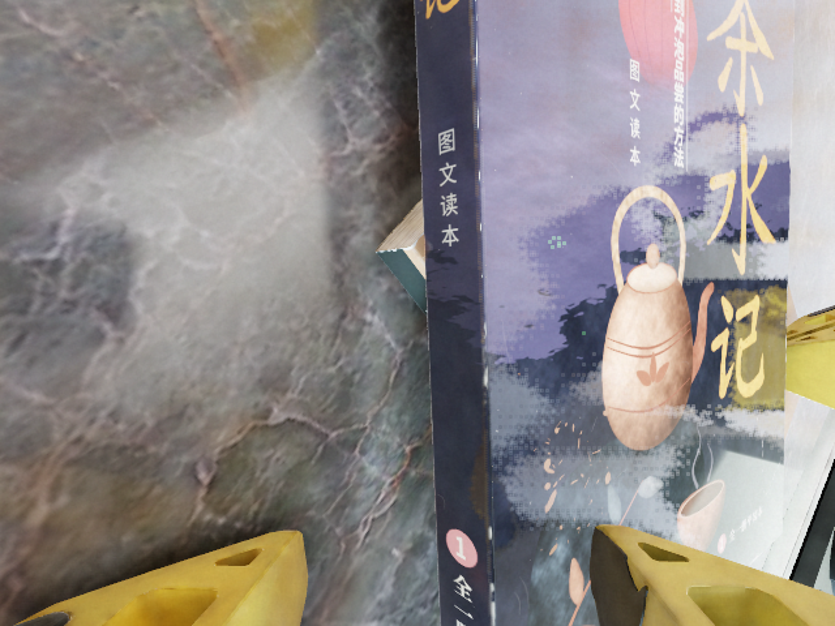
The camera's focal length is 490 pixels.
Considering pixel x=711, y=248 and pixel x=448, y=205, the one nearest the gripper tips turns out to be pixel x=448, y=205.
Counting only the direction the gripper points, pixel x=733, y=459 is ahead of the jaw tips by 0.059 meters.
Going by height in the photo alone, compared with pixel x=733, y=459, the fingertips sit lower.
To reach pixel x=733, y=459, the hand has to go right.
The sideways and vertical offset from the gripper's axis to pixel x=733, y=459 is 0.090 meters right and 0.022 meters down.
